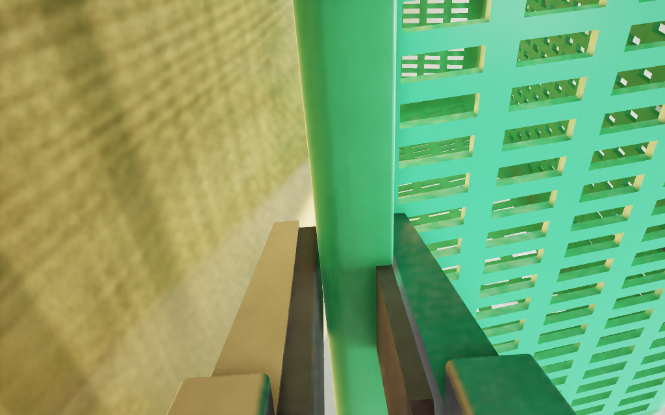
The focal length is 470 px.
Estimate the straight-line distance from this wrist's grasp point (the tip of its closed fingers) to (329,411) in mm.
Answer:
324

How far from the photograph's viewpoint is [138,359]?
0.514 feet

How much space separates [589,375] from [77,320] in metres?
0.139

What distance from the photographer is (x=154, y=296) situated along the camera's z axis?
0.162 m

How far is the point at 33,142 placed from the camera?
0.110m

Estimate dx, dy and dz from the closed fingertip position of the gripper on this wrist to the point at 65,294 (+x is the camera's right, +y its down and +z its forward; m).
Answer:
(-0.072, 0.014, 0.044)

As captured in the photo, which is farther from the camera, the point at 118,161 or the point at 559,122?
the point at 559,122

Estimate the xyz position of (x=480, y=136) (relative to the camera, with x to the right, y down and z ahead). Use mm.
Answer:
(23, -11, 73)

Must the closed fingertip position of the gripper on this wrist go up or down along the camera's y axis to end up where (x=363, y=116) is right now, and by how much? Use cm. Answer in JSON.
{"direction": "up", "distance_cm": 1.8}

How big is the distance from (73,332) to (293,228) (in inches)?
3.47

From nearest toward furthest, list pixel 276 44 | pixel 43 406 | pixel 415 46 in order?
pixel 415 46
pixel 43 406
pixel 276 44

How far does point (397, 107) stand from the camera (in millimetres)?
67

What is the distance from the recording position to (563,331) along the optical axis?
0.113 m

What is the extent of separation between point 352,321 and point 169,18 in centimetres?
13.3

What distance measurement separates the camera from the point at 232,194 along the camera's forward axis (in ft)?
0.701

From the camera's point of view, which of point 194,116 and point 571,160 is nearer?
point 571,160

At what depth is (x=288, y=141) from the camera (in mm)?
281

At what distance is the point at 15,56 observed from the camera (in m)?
0.104

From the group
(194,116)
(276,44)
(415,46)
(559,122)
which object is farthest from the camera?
(276,44)

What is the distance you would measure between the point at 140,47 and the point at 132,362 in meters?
0.100

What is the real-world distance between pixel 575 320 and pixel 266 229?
17.8 cm

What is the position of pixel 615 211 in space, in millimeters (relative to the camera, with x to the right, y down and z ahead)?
(104, 1, 173)

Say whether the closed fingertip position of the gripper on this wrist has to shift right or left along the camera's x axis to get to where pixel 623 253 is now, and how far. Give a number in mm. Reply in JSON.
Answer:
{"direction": "right", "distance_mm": 58}

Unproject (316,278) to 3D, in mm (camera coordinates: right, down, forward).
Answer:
(-2, 9, 61)

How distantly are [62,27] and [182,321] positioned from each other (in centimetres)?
11.1

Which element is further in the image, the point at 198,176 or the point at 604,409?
the point at 198,176

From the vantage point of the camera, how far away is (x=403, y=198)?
79mm
